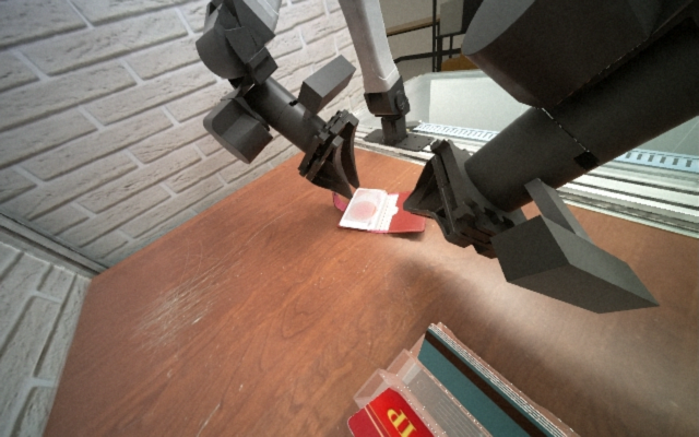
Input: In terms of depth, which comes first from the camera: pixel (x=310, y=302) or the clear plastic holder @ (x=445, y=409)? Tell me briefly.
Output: The clear plastic holder @ (x=445, y=409) is closest.
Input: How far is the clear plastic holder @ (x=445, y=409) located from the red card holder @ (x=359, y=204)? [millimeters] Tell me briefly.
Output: They're about 293 mm apart.
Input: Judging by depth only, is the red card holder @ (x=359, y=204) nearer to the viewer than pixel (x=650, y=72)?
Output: No.
